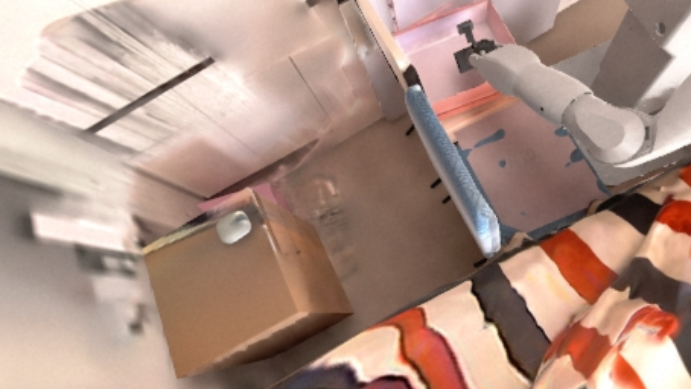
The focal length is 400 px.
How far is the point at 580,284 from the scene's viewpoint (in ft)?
3.06

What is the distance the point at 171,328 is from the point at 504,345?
88.6 centimetres

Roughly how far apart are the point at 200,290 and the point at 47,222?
0.40 meters

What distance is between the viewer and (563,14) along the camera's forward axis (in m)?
1.76

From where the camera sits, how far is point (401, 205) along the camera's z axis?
173.0cm

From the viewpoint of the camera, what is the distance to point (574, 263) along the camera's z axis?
95.0cm

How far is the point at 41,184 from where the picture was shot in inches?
40.73

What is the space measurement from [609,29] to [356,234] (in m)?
1.41

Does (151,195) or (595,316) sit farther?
(151,195)

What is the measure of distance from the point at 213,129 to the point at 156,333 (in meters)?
0.70

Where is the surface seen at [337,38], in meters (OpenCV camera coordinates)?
(-0.024, -0.520, 1.332)

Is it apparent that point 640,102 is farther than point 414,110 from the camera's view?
Yes

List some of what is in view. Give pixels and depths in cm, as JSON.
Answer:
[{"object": "small rounded silvery block", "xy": [232, 228], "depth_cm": 111.7}, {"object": "beige folding chair", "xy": [391, 47], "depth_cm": 86.0}]

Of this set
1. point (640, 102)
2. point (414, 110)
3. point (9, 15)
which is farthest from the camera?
point (640, 102)

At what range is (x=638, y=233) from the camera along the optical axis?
0.93 m

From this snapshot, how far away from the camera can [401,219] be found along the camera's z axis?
67.43 inches

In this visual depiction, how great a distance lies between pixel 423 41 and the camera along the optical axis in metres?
1.40

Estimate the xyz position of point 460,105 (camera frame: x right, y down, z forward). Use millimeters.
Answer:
(374, -287, 1273)
